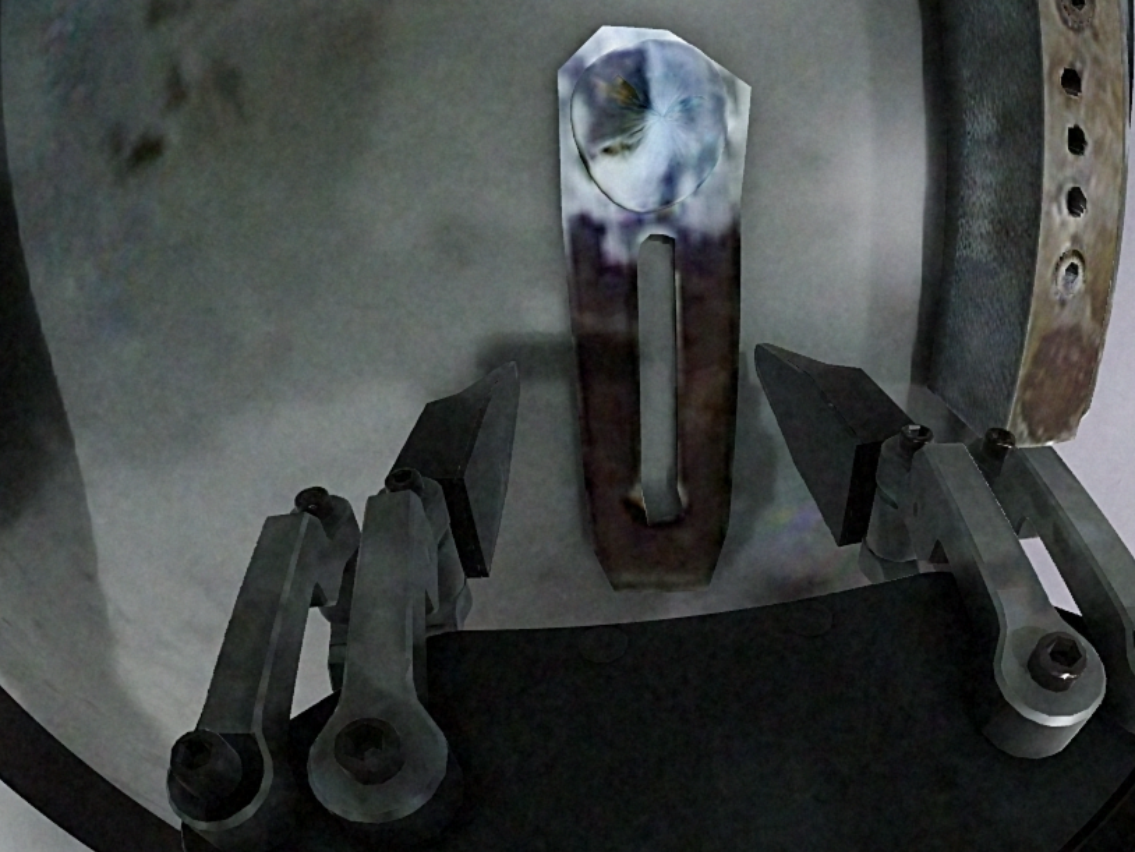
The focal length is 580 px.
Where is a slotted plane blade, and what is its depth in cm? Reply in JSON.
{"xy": [672, 109], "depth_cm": 11.7}
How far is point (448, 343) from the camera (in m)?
0.150
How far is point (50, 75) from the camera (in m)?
0.119
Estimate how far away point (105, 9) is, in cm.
11.3
